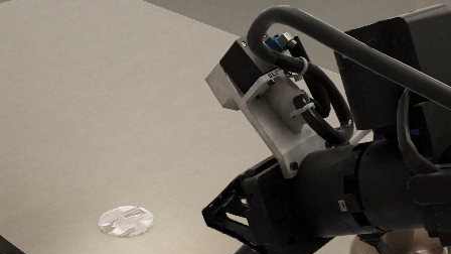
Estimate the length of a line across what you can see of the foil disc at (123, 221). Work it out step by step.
Physical span ≈ 7.9 cm
Opposite edges: (98, 221), (154, 221)
Span in pixels = 154 − 98 = 56 px
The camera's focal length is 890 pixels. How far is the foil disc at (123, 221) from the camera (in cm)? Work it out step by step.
Depth = focal length × physical span ÷ span in pixels = 890 × 7.9 ÷ 56 = 125.6 cm
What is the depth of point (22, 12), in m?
2.073
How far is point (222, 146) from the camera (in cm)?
149.0
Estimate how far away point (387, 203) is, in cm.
51.8
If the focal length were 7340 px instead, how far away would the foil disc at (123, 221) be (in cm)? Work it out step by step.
Depth = focal length × physical span ÷ span in pixels = 7340 × 7.9 ÷ 56 = 1035.5 cm
